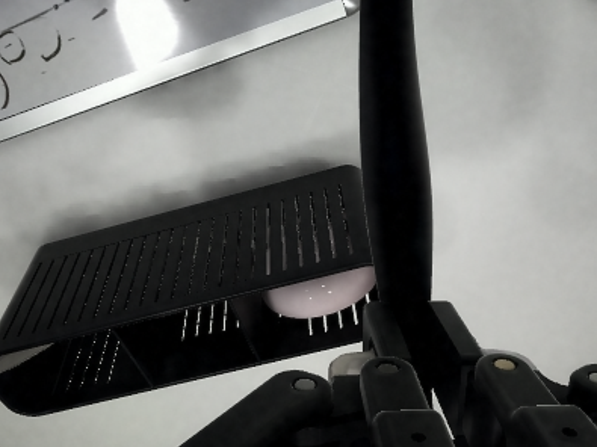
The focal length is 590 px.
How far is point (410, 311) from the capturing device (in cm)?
16.5

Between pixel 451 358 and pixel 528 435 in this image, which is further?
pixel 451 358

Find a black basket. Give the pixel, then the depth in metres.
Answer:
(209, 234), 0.389 metres

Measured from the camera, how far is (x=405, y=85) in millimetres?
189

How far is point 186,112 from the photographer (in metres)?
0.382

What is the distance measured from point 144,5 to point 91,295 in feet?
0.584

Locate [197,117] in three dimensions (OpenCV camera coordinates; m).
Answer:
(-0.066, -0.069, 0.384)

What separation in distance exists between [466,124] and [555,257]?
0.524 feet

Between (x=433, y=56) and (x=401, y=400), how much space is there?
296 mm

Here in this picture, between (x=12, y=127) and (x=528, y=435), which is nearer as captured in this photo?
(x=528, y=435)

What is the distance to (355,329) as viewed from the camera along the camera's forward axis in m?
0.364

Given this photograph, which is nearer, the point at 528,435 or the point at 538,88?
the point at 528,435

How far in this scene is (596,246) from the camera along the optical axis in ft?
1.555

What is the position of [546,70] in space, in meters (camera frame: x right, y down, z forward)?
(0.160, -0.099, 0.375)

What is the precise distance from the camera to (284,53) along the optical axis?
1.181ft

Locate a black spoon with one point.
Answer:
(405, 275)

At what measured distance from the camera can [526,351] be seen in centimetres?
55.4

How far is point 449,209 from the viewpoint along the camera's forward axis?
0.442 m

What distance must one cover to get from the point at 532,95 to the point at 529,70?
19mm
